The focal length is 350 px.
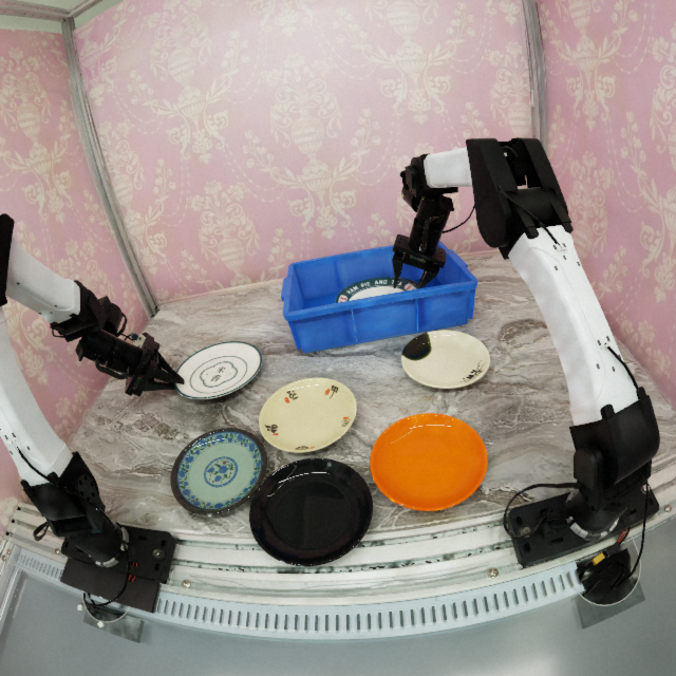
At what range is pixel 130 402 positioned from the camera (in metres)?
0.629

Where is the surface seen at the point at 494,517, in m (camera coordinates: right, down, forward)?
(0.184, 0.210, 0.347)

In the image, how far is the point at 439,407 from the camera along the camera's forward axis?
506mm

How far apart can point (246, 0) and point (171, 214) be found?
2.030 ft

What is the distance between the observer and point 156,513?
1.357 feet

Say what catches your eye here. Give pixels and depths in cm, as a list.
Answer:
- orange plate [410, 464]: 42.9 cm
- black plate [319, 530]: 37.2 cm
- patterned plate [201, 467]: 47.2 cm
- white plate [216, 361]: 68.3 cm
- cream plate [447, 351]: 59.9 cm

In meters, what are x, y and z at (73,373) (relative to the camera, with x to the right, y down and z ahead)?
(-0.627, 0.084, 0.666)

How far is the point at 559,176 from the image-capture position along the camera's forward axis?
709 millimetres

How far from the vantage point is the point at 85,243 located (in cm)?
73.3

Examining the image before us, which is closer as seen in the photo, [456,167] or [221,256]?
[456,167]

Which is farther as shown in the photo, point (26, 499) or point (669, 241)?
point (26, 499)

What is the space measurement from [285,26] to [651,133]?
804 millimetres

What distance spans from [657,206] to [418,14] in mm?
671

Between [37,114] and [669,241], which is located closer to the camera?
[669,241]

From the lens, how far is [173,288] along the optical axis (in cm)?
100.3

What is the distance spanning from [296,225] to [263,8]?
1.944ft

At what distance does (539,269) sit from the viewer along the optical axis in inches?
11.98

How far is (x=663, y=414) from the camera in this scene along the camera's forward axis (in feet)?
1.236
